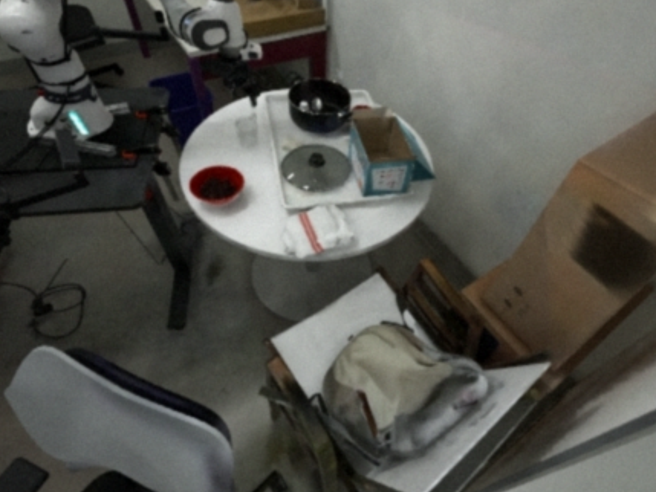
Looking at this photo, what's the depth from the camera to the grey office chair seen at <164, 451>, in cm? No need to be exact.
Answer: 67 centimetres
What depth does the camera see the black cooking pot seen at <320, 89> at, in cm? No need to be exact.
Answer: 165 centimetres
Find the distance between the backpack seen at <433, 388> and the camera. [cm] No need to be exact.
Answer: 90 centimetres
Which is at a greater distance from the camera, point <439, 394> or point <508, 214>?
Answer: Point <508, 214>
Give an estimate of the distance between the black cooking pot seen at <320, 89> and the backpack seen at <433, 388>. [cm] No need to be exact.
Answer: 125 centimetres
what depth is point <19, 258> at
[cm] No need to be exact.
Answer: 211 centimetres
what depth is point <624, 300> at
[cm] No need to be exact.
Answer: 71 centimetres
